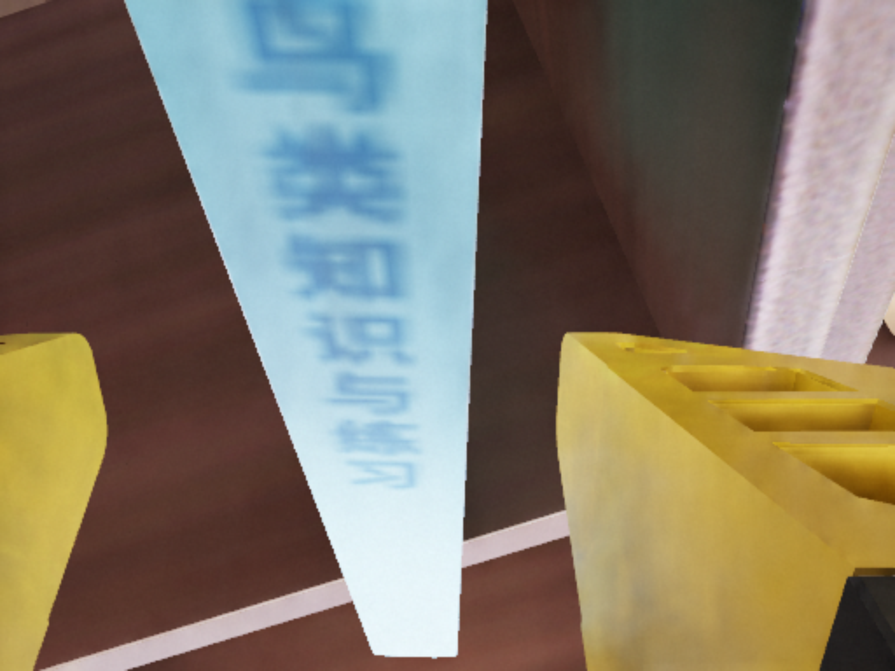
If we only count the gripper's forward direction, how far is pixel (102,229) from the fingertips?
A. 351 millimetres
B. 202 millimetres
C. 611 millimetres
B.
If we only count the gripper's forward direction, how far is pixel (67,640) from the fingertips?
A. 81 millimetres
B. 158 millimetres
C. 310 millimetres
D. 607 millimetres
A.
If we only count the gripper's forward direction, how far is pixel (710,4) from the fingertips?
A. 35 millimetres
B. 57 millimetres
B.
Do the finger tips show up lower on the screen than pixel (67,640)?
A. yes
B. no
B.
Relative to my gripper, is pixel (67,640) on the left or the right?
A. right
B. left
B.
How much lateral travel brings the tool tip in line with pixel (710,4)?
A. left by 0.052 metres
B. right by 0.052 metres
B.
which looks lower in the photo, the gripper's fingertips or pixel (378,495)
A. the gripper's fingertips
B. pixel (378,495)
B.
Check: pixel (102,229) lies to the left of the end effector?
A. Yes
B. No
A.
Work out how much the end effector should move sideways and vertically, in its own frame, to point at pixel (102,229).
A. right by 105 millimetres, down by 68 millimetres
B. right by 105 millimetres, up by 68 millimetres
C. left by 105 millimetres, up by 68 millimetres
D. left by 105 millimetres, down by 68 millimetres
D.
